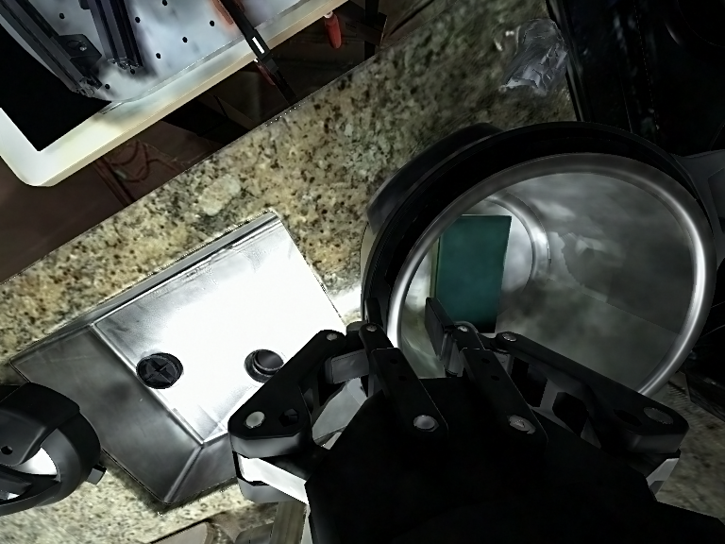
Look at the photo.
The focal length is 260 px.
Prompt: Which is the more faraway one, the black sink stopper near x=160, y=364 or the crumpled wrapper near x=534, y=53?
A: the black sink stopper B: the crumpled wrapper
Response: A

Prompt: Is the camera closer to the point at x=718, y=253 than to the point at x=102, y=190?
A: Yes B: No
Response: A

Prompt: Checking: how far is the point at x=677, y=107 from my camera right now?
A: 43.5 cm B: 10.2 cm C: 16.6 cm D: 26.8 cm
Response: D

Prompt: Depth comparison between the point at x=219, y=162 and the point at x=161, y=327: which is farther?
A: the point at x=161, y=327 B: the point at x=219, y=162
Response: A

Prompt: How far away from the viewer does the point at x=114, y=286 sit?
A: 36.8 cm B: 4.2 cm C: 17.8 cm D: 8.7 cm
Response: A

